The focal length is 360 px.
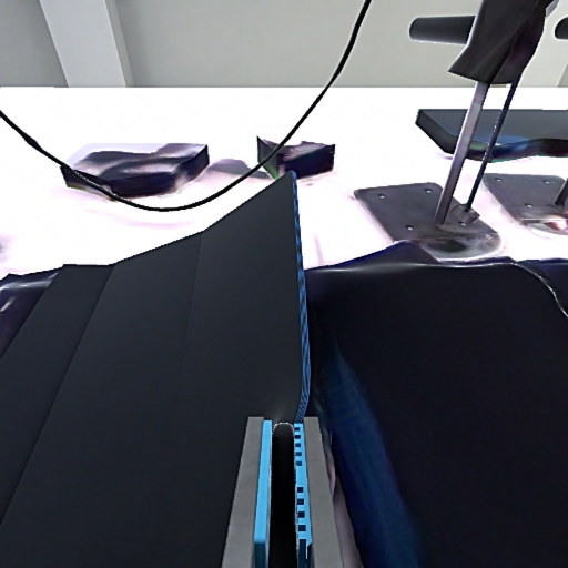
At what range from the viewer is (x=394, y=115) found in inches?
43.90

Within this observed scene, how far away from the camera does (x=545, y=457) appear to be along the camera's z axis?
266mm

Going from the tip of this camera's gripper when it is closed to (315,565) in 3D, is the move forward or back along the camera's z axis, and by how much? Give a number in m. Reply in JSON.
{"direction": "back", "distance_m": 0.054}

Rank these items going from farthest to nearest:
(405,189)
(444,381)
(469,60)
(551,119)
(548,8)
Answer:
(551,119), (405,189), (469,60), (548,8), (444,381)

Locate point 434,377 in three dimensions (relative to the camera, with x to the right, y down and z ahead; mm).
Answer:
(135, 84, 320)

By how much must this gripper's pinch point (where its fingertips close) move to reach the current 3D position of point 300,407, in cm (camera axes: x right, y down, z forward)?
(0.8, -0.3, 3.0)

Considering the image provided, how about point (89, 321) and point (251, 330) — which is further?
point (89, 321)

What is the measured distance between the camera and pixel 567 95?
1355mm

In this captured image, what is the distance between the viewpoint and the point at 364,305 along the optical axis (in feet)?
1.292

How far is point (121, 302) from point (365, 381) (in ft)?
0.835

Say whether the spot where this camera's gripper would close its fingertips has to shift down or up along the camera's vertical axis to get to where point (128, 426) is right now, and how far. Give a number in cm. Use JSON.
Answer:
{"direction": "down", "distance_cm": 3.5}

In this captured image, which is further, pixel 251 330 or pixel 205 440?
pixel 251 330

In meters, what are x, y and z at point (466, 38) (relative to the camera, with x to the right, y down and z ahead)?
(0.234, -0.315, 0.455)

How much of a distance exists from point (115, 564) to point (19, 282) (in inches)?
16.04

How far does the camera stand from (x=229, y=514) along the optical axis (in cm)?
16.1

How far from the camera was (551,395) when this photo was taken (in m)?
0.308

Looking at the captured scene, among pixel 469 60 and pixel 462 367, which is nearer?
pixel 462 367

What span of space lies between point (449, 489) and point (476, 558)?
3.9cm

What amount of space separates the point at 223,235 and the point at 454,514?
0.297 m

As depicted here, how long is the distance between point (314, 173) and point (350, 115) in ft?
1.602

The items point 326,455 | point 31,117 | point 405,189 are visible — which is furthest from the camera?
point 31,117

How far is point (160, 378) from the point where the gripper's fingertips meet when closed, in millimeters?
154

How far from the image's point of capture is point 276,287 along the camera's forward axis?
9.87 inches

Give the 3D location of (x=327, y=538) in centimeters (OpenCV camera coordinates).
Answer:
(1.1, 6.6, 9.2)

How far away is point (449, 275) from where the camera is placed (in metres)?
0.435

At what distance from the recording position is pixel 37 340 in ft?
1.148

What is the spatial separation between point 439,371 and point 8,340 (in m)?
0.420
